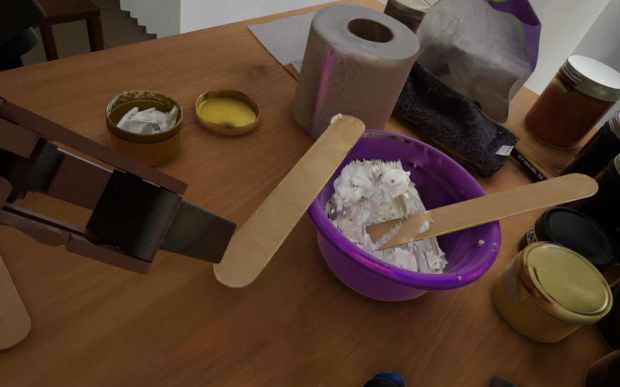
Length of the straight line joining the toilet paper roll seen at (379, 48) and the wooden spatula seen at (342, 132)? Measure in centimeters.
about 9.2 centimeters
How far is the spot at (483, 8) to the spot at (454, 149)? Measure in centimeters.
about 18.2 centimeters
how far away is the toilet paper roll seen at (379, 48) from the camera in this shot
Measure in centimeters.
about 38.7 centimeters
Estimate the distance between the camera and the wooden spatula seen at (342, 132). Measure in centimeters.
about 36.0 centimeters
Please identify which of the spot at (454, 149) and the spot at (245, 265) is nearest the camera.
the spot at (245, 265)
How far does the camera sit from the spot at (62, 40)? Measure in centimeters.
about 171.1 centimeters
